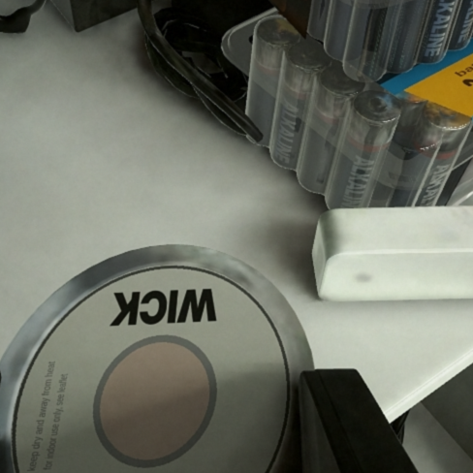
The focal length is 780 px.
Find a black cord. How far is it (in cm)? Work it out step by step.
Location: (172, 19)
Endpoints: (167, 83), (219, 42)
Apparent size = sqrt((219 - 167)**2 + (83 - 42)**2) = 66 px
Physical size ~ 2.5 cm
Distance from the camera = focal length * physical size / apparent size = 780 * 2.5 / 66 = 29.5 cm
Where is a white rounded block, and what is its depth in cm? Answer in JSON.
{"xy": [421, 264], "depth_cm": 22.3}
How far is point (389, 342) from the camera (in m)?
0.230
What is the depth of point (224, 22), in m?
0.286
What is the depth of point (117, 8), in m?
0.320
